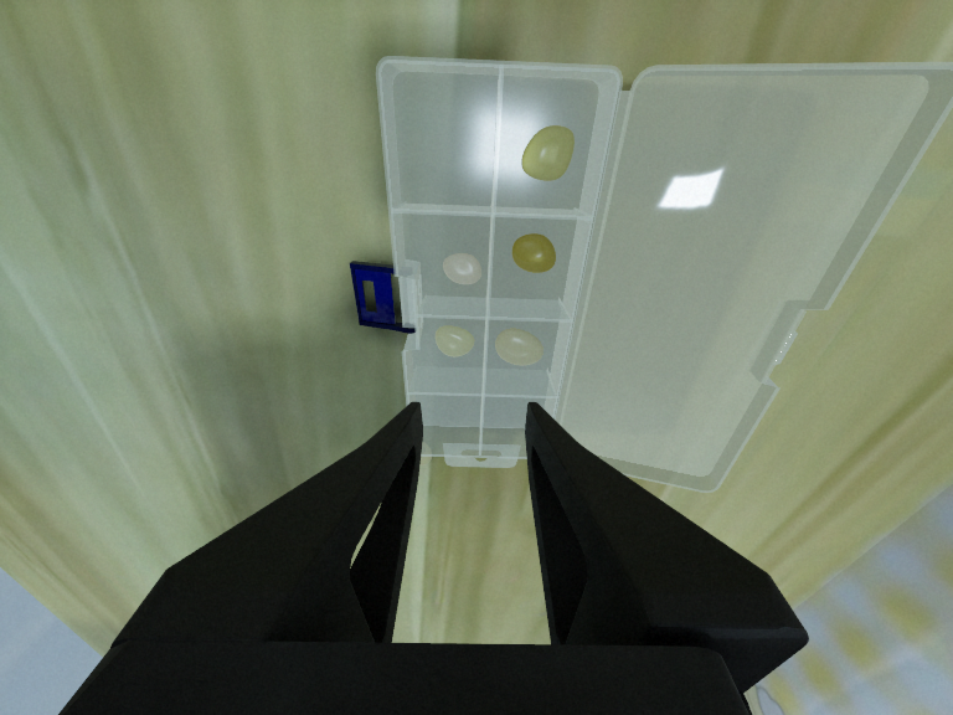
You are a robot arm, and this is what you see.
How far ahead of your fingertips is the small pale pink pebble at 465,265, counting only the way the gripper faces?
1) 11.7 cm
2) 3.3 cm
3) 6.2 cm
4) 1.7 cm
2
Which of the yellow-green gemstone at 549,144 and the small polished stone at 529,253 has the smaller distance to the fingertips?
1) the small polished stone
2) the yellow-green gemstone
1
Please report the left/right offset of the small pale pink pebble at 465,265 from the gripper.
0.3 cm left
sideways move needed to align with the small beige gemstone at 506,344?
1.3 cm right
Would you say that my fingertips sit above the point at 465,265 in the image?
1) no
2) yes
1
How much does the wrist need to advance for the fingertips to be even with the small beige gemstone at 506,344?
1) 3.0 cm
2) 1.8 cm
1
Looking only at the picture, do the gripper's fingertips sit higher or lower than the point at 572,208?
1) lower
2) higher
1
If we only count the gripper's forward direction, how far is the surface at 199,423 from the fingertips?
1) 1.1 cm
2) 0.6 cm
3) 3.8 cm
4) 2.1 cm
3
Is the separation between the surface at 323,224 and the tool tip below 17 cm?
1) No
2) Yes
2
